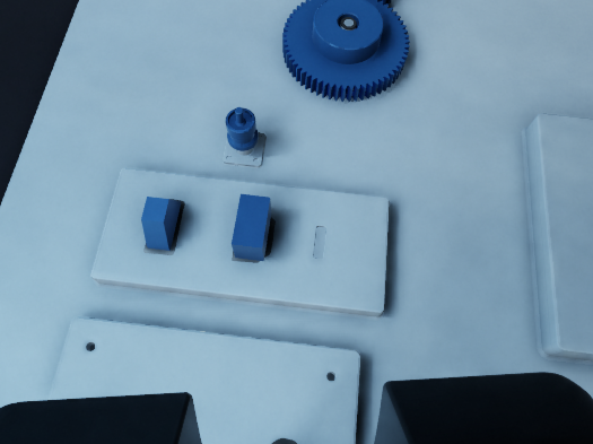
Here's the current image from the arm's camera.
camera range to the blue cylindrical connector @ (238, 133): 209 mm
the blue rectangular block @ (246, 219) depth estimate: 193 mm
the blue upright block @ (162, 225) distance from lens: 193 mm
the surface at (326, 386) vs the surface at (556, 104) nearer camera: the surface at (326, 386)
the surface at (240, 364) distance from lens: 189 mm
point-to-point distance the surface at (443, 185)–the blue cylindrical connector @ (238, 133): 95 mm
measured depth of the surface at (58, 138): 233 mm
